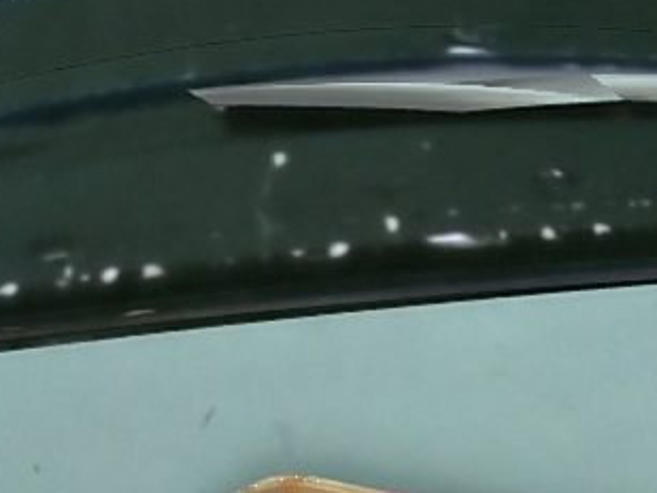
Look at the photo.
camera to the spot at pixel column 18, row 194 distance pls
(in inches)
Close to 7.9 inches.
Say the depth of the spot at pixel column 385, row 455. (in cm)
Approximately 17.9 centimeters.
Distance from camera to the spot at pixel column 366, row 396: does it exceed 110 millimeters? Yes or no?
Yes.
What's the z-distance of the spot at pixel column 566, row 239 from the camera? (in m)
Somewhere near 0.195 meters.
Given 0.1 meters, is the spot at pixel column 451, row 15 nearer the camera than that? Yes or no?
No.
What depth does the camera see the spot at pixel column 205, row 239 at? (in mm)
About 196 millimeters.
